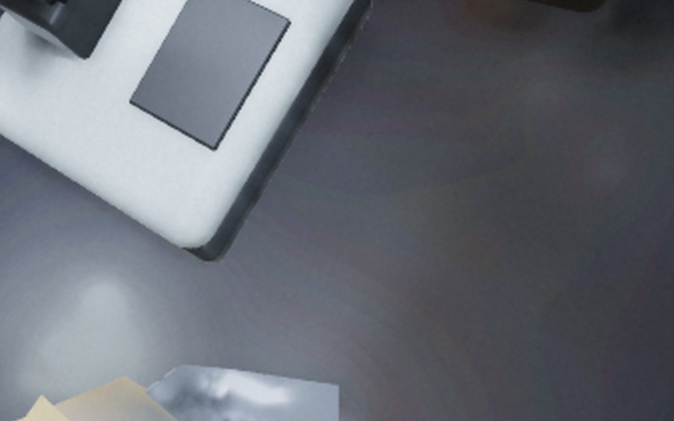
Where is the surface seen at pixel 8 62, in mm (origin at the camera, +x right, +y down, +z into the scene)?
(-500, -220, 705)

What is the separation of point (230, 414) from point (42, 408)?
0.503 meters

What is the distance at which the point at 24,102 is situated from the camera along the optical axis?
27.20 inches

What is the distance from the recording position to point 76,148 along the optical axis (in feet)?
2.204

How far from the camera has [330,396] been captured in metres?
0.736

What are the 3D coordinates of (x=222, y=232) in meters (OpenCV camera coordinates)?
(-0.182, 0.036, 0.729)

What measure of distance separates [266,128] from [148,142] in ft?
0.539

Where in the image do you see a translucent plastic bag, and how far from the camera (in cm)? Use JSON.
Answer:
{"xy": [228, 410], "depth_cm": 71.7}

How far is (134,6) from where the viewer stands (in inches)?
27.84

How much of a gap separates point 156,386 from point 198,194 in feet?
1.102

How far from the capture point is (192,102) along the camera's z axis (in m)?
0.666

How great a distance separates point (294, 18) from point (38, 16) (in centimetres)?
33.1

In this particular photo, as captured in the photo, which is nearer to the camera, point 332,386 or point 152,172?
point 152,172

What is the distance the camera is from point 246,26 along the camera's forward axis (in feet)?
2.236

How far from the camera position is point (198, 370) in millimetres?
744

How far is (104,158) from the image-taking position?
666mm
